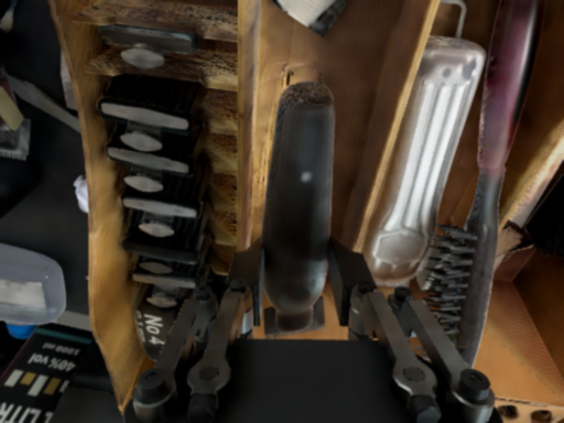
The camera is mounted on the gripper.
The nearer to the camera, of the spot at <259, 21> and the hairbrush at <516, 51>, is the hairbrush at <516, 51>.
The clipper guard at <151, 56> has a depth from the camera of 17.0 cm.
From where the picture was taken, the spot at <15, 67> is about 23.7 cm away.
Taking depth into account, the clipper guard at <151, 56> and the spot at <123, 62> are 2.6 cm apart.
The distance between the lens and the black trimmer at <304, 227> is 16.6 cm.
The distance from the camera to the spot at <446, 121> is 19.0 cm.
Looking through the camera, the spot at <405, 388> is about 8.7 cm away.
The estimated distance from the black trimmer at <304, 227> to the hairbrush at <516, 51> is 13.2 cm.
